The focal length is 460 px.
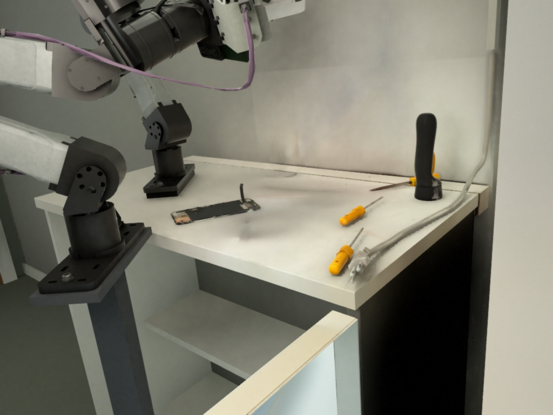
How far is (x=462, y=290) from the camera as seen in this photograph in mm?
797

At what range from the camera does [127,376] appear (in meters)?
0.652

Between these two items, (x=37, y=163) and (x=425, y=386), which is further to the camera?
(x=425, y=386)

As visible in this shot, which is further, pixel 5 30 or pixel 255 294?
pixel 255 294

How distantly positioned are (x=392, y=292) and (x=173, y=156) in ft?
1.875

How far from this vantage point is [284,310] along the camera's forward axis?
1.174m

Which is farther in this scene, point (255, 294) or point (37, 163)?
point (255, 294)

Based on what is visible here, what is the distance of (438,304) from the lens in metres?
0.712

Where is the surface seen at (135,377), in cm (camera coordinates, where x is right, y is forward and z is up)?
(-20.2, 65.7, -24.3)

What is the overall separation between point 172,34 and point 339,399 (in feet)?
1.565

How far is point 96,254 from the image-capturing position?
1.907 ft

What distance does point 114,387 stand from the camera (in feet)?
2.161

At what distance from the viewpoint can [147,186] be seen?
3.036ft

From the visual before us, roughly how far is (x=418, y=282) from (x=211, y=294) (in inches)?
32.94

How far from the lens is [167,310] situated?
4.246 feet

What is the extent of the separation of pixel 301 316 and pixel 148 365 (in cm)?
47.9

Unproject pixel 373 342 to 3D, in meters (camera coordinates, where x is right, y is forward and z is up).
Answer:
(0.117, 0.555, -0.163)

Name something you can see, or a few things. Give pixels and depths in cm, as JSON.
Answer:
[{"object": "yellow screwdriver", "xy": [348, 252], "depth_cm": 56.5}, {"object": "black phone display", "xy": [187, 218], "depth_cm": 77.8}, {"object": "black rounded cylinder", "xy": [426, 132], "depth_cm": 73.2}]
